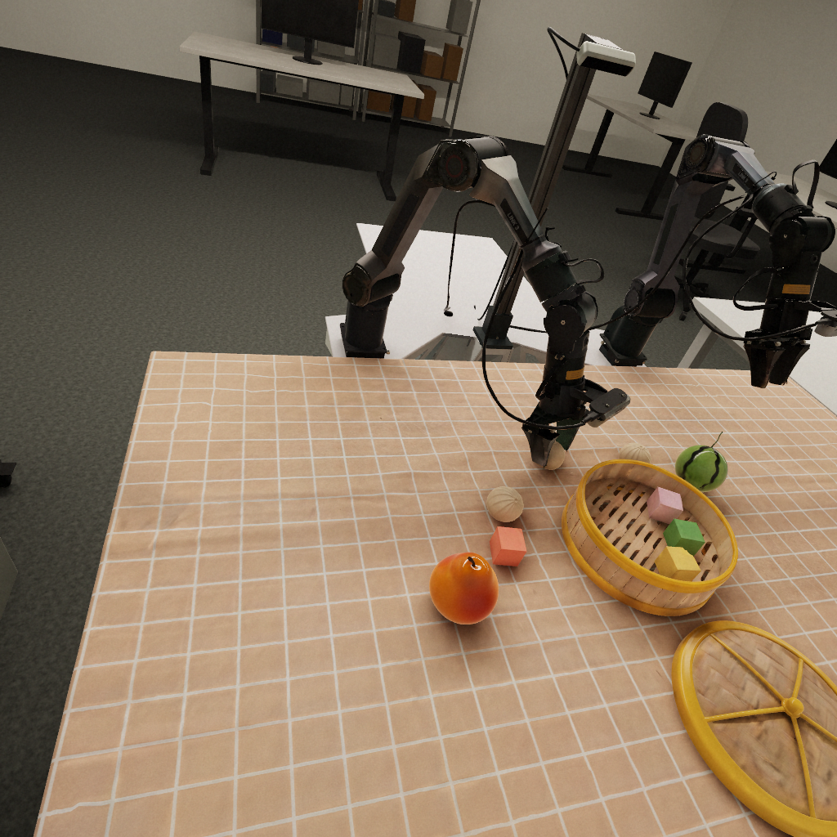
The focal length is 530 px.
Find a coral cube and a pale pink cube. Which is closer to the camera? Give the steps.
Coral cube: at (504, 554), depth ≈ 67.4 cm
Pale pink cube: at (670, 508), depth ≈ 74.9 cm
Compare the depths: 67.4 < 74.9
Closer: coral cube
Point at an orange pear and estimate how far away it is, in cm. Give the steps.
Location: (458, 591)
Opposite edges: (448, 555), (480, 621)
Span in the image = √((480 - 448)² + (621 - 555)²) = 73 px
Real span ≈ 7.9 cm
Depth = focal length × real span / span in the image = 530 × 7.9 / 73 = 57.4 cm
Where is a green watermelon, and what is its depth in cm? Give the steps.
Location: (691, 467)
Opposite edges: (695, 445), (716, 488)
Span in the image = √((716 - 695)² + (488 - 445)²) = 48 px
Real span ≈ 7.4 cm
Depth = focal length × real span / span in the image = 530 × 7.4 / 48 = 81.7 cm
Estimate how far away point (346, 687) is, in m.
0.536
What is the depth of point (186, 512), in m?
0.656
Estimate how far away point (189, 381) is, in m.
0.843
